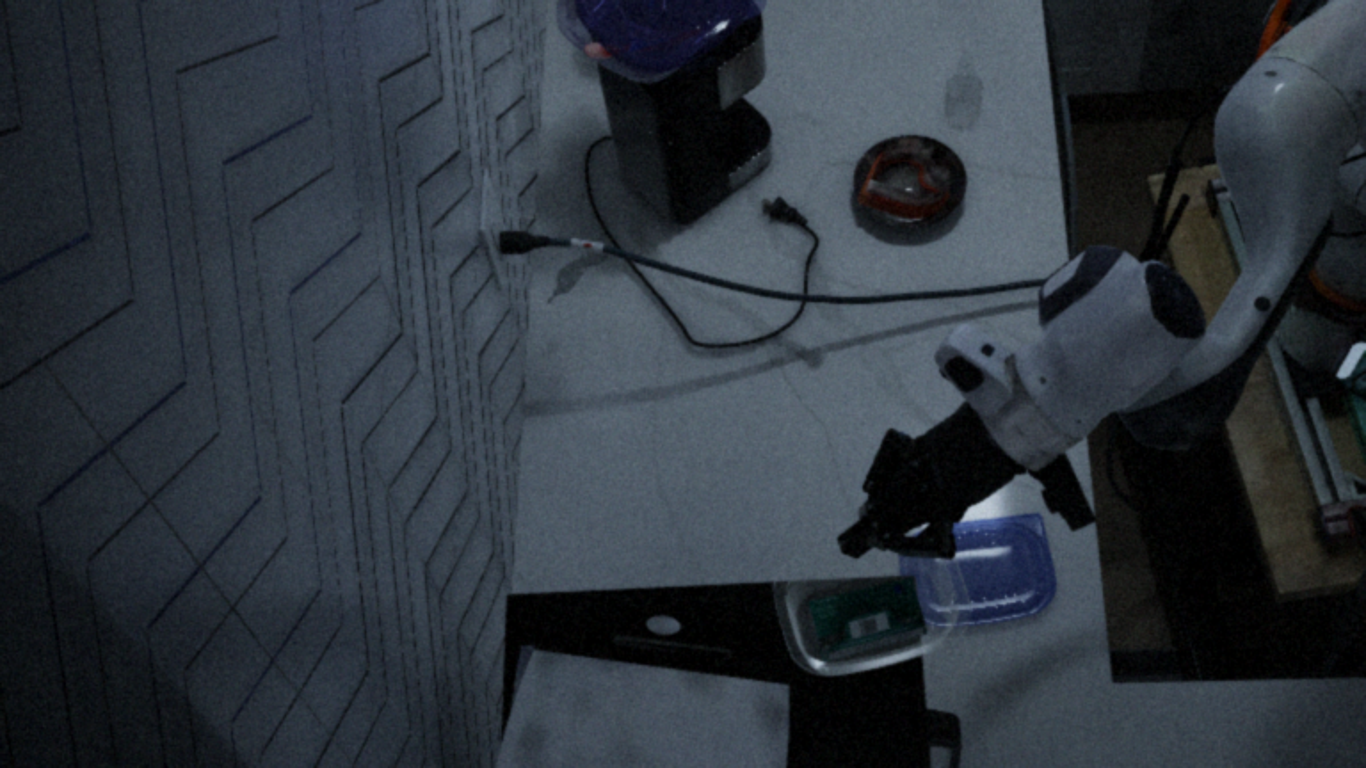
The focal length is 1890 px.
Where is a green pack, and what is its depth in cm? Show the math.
Pixel: (831, 617)
Edges: (814, 632), (919, 606)
Size in the image = √((919 - 814)² + (632 - 606)²) = 108 px
Real size ≈ 9.3 cm
Distance from the camera = focal length × real size / size in the image = 1890 × 9.3 / 108 = 162.8 cm
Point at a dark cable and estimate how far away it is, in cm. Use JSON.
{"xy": [859, 299], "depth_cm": 213.6}
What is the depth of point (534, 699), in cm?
163.3
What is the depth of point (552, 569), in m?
2.074
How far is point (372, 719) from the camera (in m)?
1.444
